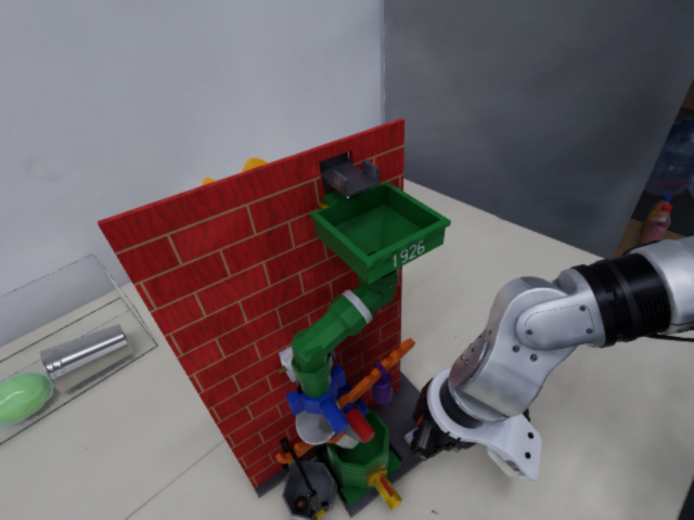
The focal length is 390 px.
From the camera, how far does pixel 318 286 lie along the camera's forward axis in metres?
0.323

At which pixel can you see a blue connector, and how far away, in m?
[313, 407], 0.308 m

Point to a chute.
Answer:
(339,177)

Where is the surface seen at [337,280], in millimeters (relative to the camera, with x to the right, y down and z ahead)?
(-8, 17, 332)

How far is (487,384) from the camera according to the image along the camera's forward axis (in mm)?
289

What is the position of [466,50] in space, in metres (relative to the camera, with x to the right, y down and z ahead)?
(0.277, -0.485, 0.898)

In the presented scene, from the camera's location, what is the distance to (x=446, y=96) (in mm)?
966

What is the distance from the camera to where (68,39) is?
53.1 cm

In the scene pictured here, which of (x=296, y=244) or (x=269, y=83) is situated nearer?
(x=296, y=244)

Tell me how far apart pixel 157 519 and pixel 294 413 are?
0.253 meters

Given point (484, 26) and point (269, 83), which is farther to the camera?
point (484, 26)

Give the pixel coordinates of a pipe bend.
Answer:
[309, 341]

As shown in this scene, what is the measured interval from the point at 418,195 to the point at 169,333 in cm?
71.4

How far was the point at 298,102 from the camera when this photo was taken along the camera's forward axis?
0.818m

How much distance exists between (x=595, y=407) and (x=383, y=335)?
0.955ft

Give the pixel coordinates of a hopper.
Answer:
[373,243]

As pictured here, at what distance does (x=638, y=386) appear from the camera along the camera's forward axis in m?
0.495

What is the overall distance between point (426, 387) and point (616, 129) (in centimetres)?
101.1

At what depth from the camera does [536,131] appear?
102.5 centimetres

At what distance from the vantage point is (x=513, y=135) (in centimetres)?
103.2

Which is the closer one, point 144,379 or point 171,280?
point 171,280

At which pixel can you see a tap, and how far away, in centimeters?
[385,483], 38.9 centimeters

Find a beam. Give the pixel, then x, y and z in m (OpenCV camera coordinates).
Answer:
[345,400], at (-0.001, 0.126, 0.349)
